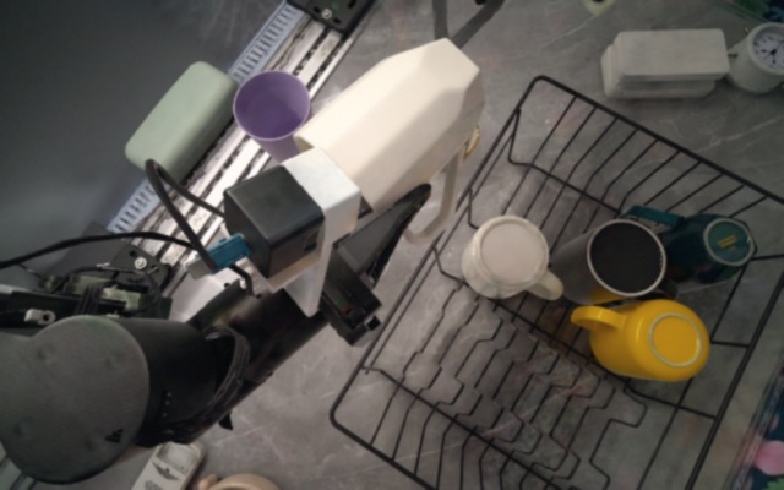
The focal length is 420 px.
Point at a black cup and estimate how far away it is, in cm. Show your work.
Pixel: (604, 276)
Opposite edges: (612, 219), (616, 300)
Span in the image = sqrt((616 - 612)^2 + (300 - 219)^2) = 81 px
Actual span ≈ 8.4 cm
Distance = focal length * actual span / span in the image = 420 * 8.4 / 81 = 43.6 cm
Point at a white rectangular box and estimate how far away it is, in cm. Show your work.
Pixel: (638, 60)
Opposite edges: (665, 30), (666, 97)
Span in the image = sqrt((666 - 665)^2 + (97 - 30)^2) = 67 px
Actual span ≈ 8.8 cm
Distance = focal length * actual span / span in the image = 420 * 8.8 / 67 = 55.2 cm
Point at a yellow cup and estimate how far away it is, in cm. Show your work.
Pixel: (647, 344)
Opposite edges: (640, 301), (640, 378)
Span in the image = 378 - 301 = 77 px
Actual span ≈ 8.1 cm
Distance = focal length * actual span / span in the image = 420 * 8.1 / 77 = 44.2 cm
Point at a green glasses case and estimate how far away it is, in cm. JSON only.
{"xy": [180, 121], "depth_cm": 55.4}
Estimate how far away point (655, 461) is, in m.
0.511
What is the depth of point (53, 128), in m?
0.611
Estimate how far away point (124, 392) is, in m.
0.155
